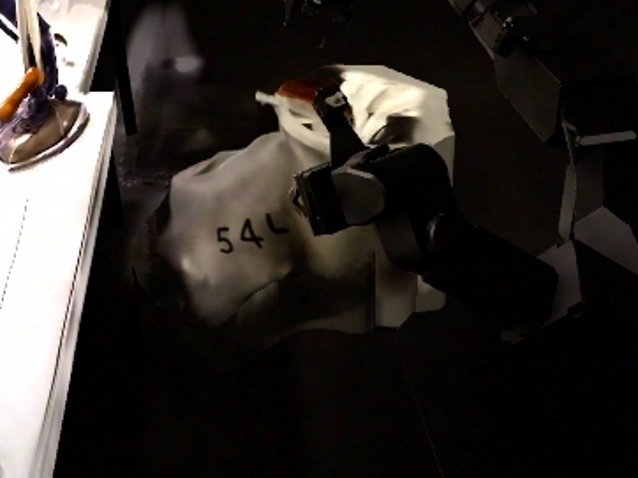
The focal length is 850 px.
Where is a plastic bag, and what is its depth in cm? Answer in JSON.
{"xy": [228, 231], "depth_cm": 212.1}
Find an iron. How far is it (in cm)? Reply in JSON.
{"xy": [29, 119], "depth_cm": 158.1}
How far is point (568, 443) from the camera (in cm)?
157.2
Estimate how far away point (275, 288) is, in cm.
213.4
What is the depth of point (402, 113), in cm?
209.9
